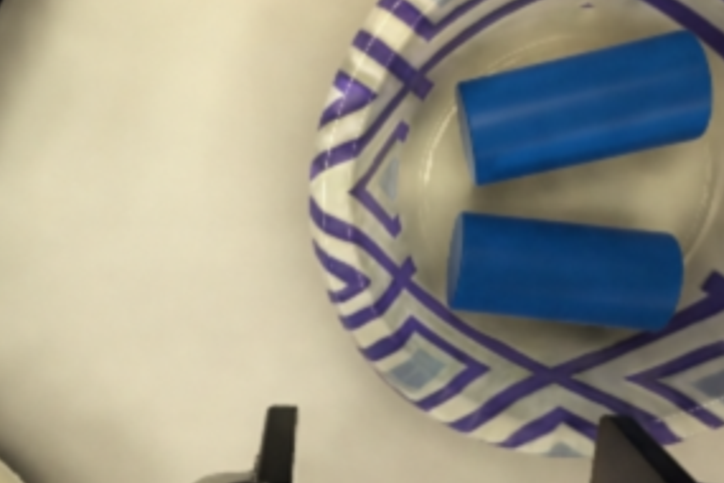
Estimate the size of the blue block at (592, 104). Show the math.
Actual size: about 6.3 cm
Opposite edges: (460, 133), (711, 79)
Apparent size = sqrt((711 - 460)^2 + (133 - 79)^2) = 257 px
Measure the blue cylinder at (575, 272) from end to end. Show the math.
Actual size: about 6.4 cm
Opposite edges: (447, 259), (683, 284)
Apparent size = sqrt((683 - 447)^2 + (284 - 259)^2) = 237 px
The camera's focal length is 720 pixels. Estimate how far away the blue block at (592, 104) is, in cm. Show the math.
Distance = focal length * actual size / apparent size = 720 * 6.3 / 257 = 17.6 cm
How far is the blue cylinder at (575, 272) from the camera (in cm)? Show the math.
Distance = focal length * actual size / apparent size = 720 * 6.4 / 237 = 19.4 cm
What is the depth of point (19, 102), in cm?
22.6
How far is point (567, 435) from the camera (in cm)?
20.4
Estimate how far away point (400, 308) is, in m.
0.207
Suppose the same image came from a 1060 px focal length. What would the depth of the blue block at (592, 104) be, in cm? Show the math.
Distance = focal length * actual size / apparent size = 1060 * 6.3 / 257 = 26.0 cm
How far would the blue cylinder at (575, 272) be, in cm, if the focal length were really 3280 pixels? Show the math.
Distance = focal length * actual size / apparent size = 3280 * 6.4 / 237 = 88.6 cm
